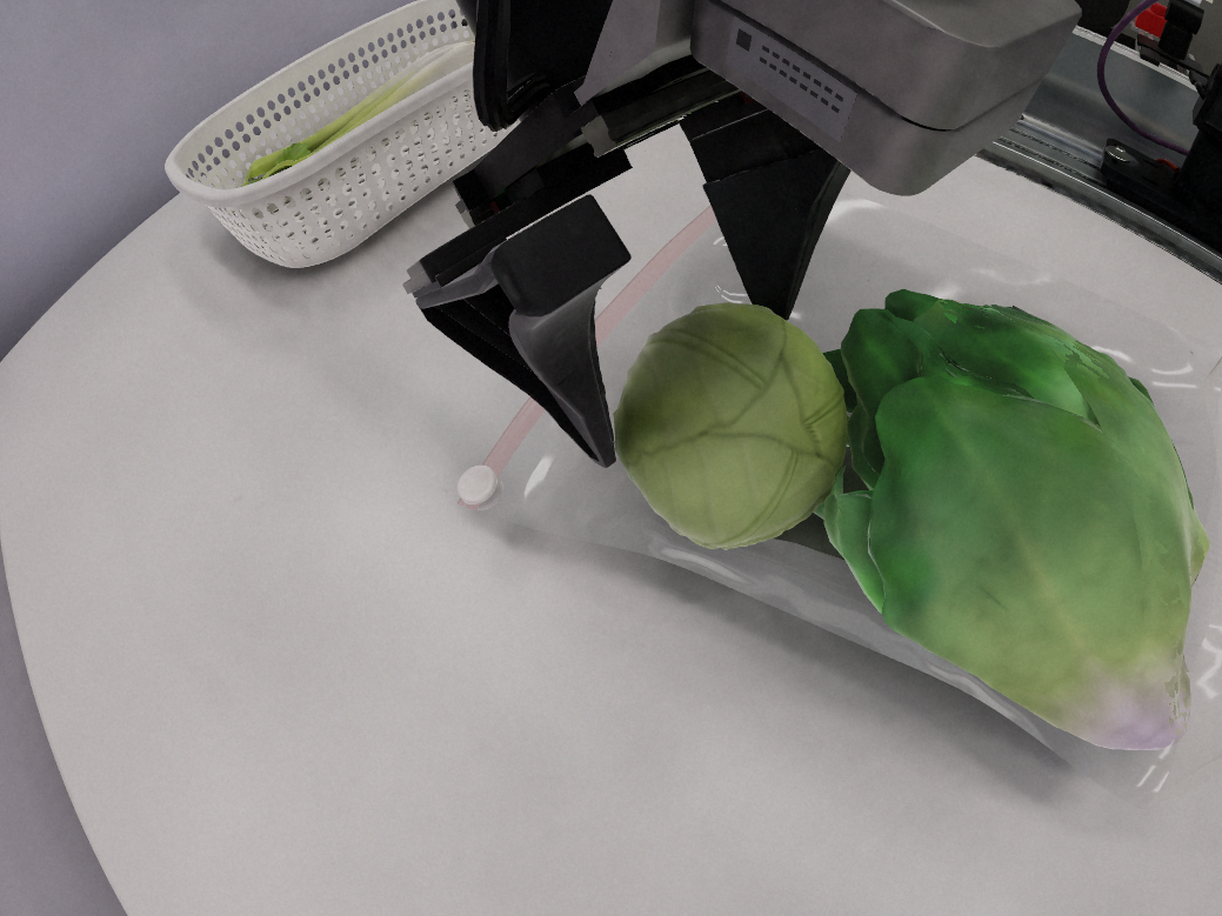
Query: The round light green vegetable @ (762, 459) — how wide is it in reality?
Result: 77 mm
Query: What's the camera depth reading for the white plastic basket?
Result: 300 mm
